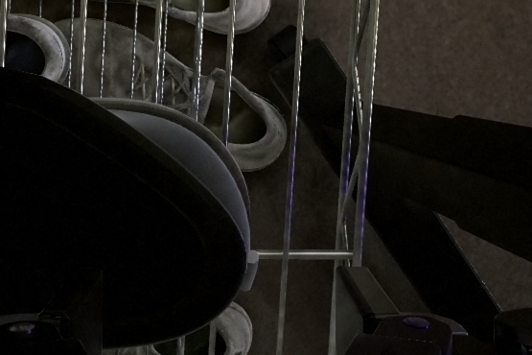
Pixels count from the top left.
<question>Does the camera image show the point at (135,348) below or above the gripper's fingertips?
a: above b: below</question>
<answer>b</answer>
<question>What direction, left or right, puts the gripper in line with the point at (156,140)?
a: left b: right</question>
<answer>a</answer>
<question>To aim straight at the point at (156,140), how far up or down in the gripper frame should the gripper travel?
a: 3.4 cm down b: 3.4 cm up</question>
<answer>b</answer>
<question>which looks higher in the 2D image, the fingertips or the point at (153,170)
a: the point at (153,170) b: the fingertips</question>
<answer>a</answer>
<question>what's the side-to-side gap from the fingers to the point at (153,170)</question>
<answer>1.9 cm left</answer>
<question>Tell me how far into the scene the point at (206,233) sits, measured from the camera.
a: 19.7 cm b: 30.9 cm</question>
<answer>a</answer>
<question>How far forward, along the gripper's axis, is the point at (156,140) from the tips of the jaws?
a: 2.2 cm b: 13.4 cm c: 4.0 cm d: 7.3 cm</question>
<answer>c</answer>
